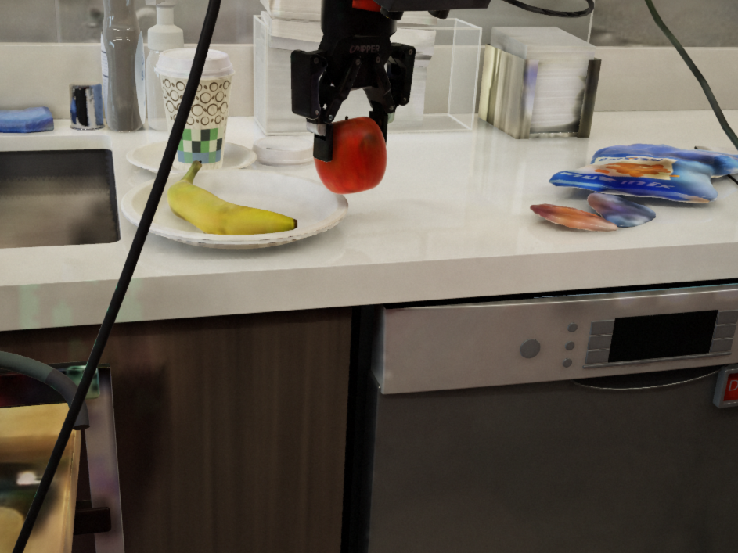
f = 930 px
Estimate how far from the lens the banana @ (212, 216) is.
86 cm
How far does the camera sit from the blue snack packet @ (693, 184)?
107 cm
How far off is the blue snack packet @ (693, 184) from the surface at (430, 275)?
39 cm
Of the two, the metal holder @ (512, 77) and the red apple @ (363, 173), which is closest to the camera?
the red apple
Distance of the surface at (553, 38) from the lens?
133 cm
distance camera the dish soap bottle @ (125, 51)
120 cm
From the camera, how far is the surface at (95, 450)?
58 cm
